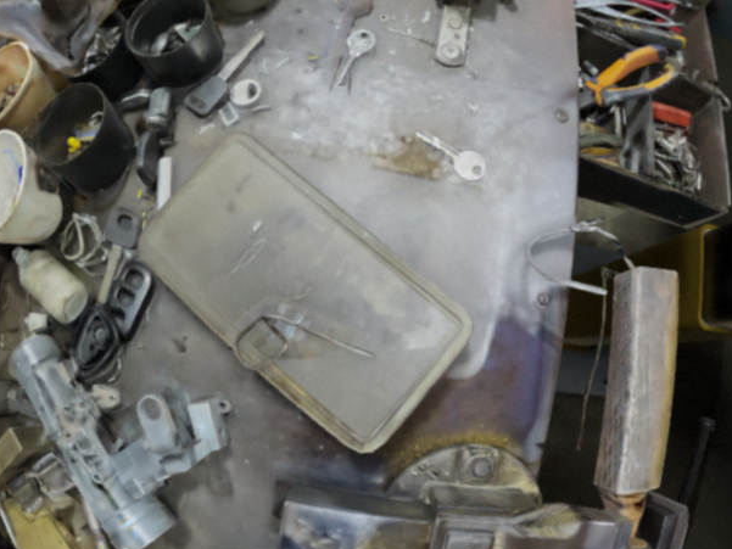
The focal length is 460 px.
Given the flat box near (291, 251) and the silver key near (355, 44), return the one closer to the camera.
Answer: the flat box
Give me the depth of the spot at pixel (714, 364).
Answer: 1.231 m
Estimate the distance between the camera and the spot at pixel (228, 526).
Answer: 0.267 m
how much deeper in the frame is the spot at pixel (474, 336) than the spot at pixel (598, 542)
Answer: 0.123 m
